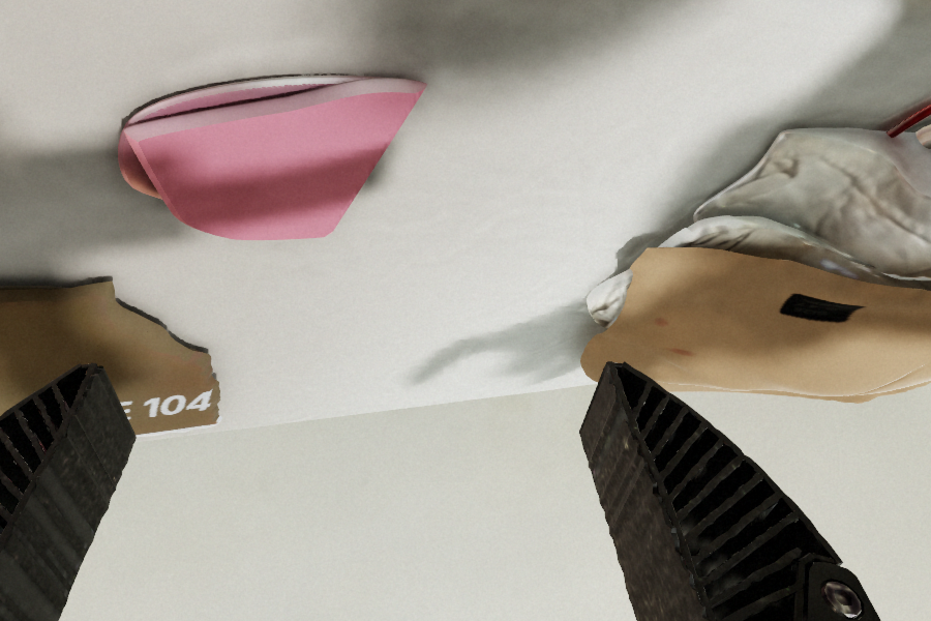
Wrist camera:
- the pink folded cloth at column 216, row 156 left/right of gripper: Left
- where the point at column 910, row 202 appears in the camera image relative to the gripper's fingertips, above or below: Above
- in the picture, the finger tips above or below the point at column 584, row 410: Above
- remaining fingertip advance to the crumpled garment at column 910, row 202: 4.5 inches
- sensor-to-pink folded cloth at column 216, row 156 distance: 7.5 inches
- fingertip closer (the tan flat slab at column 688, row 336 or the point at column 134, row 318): The point at column 134, row 318
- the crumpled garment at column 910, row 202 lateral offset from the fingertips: Right: 9.6 inches
